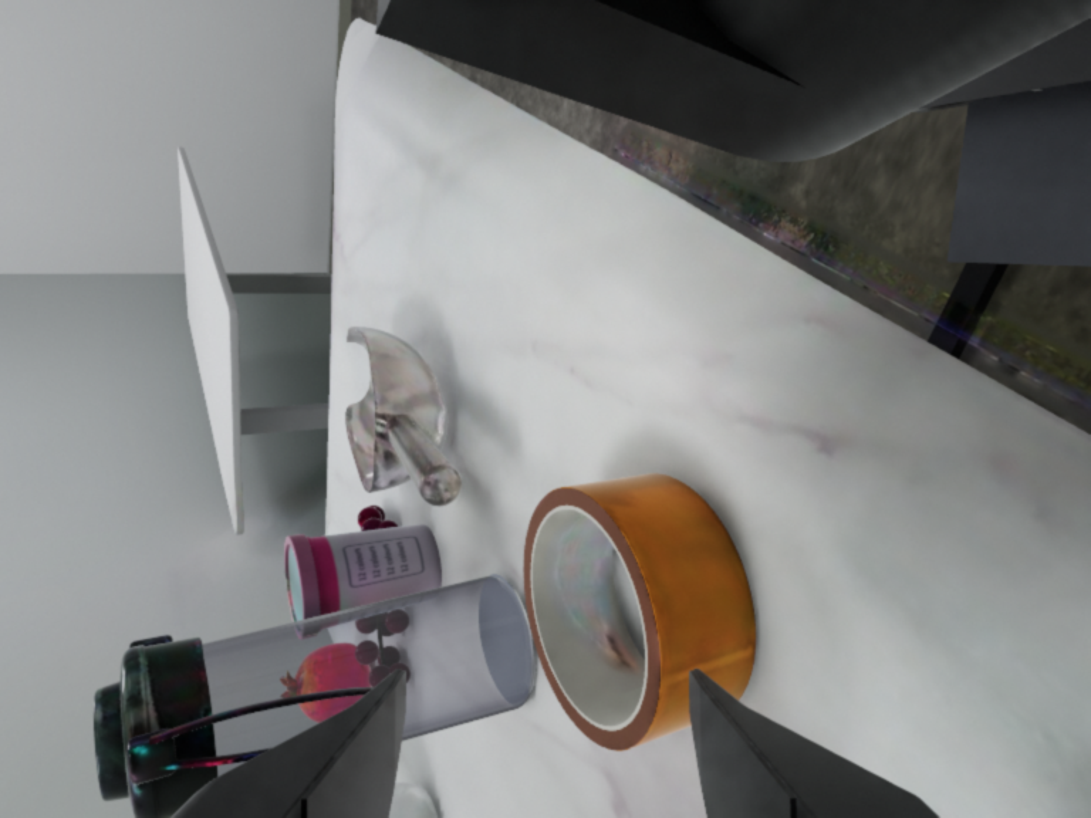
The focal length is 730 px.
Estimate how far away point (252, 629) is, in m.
1.755
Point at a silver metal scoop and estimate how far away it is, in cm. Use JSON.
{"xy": [391, 429], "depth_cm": 43.1}
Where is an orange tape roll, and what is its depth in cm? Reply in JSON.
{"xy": [612, 706], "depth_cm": 28.2}
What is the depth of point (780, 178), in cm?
114.7
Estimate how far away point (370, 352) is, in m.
0.452
